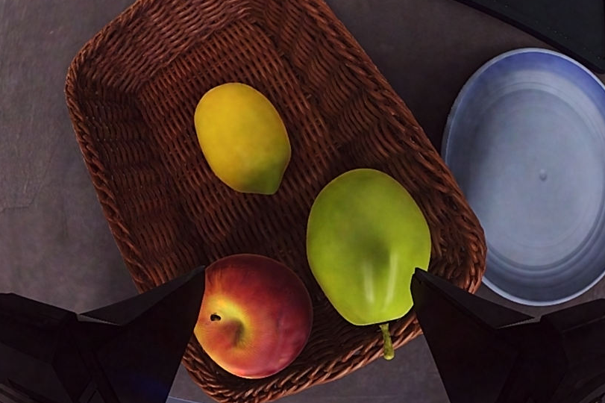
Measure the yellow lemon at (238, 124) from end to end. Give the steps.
True size ≈ 7.1 cm
Opposite edges: (225, 83), (261, 193)
Size in the image = √((261 - 225)² + (193 - 83)²) = 116 px
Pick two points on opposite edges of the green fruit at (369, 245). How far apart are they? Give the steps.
True size ≈ 6.4 cm
Opposite edges: (317, 281), (421, 211)
Size in the image = √((421 - 317)² + (281 - 211)²) = 125 px
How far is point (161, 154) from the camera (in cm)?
24.4
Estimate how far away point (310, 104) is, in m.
0.24
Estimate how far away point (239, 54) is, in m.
0.25
